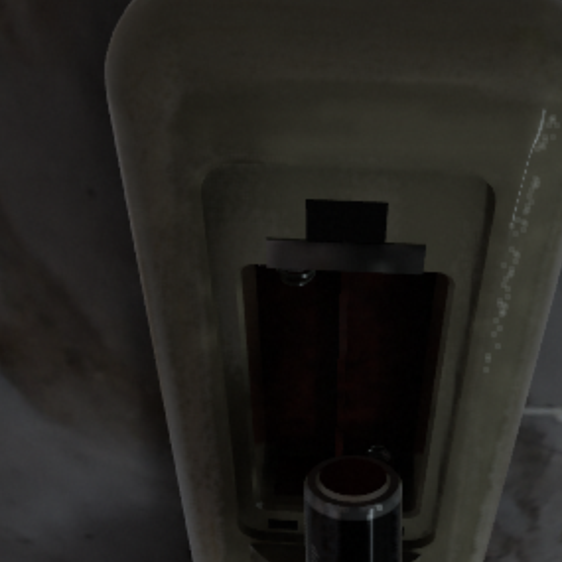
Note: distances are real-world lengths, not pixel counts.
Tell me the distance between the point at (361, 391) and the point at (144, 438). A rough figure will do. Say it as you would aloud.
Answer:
Five centimetres
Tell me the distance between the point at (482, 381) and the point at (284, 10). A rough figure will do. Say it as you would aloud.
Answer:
Five centimetres
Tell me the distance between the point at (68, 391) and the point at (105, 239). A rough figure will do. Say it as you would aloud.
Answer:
Three centimetres
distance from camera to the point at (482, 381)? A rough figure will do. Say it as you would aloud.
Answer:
Nine centimetres
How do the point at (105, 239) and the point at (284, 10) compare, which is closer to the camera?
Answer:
The point at (284, 10)
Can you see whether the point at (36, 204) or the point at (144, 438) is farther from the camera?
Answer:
The point at (144, 438)
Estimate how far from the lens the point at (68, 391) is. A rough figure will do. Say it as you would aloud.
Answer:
Thirteen centimetres
